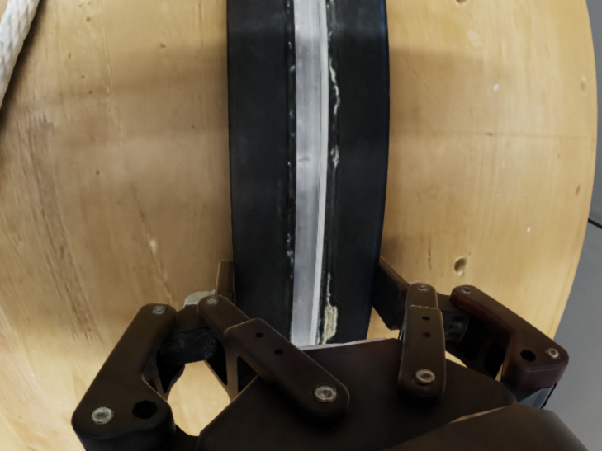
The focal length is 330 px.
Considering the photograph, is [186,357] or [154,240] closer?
[186,357]

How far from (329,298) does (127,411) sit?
0.363 feet

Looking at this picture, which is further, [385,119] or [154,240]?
[154,240]

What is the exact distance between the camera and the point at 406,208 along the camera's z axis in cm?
17.2

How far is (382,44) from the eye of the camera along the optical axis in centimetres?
12.2

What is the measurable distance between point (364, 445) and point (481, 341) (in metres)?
0.082

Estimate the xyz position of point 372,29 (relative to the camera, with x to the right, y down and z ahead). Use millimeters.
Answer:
(33, -81, 119)

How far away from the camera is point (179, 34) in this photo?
0.409 ft

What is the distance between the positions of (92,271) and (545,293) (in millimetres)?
330

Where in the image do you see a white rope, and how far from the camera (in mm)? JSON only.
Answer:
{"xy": [10, 49], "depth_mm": 95}

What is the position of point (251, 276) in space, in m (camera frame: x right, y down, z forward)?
(-0.022, 0.023, 0.146)

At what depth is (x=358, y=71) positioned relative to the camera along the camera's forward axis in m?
0.124

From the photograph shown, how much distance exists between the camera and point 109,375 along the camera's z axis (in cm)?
6.7

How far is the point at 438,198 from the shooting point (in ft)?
0.572

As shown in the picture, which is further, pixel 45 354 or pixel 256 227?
pixel 45 354

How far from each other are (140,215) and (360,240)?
0.346 ft

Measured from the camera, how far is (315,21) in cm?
12.6

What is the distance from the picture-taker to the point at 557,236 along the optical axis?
0.679 feet
